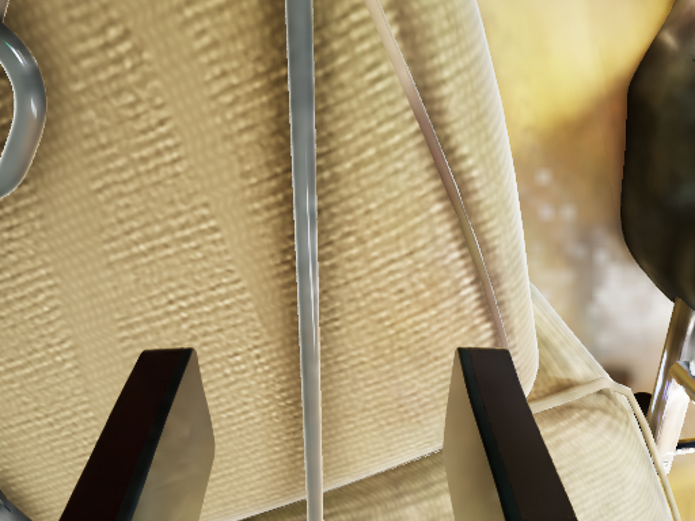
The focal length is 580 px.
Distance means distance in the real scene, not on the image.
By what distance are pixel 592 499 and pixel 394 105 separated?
0.19m

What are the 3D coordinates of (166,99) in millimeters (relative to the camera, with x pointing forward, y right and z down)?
(144, -45, -40)

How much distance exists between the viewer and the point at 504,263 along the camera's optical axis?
181mm

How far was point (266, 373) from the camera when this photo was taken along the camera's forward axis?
18.6 cm

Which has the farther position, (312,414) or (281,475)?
(281,475)

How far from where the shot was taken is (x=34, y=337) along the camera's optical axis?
17.6cm

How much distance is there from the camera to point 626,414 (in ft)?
0.83

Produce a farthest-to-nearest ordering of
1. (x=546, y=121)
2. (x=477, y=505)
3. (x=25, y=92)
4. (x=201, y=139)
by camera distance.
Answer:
(x=546, y=121), (x=201, y=139), (x=25, y=92), (x=477, y=505)

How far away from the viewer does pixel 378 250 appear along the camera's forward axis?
164 millimetres

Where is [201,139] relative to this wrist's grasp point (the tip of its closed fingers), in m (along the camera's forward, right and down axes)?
(0.066, -0.035, -0.050)

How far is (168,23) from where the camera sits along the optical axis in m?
0.14

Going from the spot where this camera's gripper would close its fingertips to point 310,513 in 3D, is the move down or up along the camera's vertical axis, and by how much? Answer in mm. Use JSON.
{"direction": "down", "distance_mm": 73}

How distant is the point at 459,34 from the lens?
0.494 feet

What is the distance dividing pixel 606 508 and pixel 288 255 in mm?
185

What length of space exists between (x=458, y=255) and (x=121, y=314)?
10.2 cm

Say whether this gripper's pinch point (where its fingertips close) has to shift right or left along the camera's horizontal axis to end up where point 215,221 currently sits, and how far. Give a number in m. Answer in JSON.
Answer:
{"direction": "left", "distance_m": 0.034}

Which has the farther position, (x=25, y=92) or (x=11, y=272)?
(x=11, y=272)

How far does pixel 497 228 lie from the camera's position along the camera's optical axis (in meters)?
0.17

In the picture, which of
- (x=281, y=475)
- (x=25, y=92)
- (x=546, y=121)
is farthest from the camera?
(x=546, y=121)

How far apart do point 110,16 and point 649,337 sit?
0.81m

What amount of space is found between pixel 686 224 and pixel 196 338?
1.836 ft

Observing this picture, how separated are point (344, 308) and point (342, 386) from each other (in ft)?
0.11

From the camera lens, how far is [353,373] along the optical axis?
0.19 metres

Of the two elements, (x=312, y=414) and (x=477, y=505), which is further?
(x=312, y=414)

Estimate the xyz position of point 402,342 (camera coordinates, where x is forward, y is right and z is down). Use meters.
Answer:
(0.183, 0.017, 0.026)

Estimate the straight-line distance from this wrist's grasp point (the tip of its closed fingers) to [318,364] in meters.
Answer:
0.09

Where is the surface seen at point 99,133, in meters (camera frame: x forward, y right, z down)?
(0.148, -0.064, -0.033)
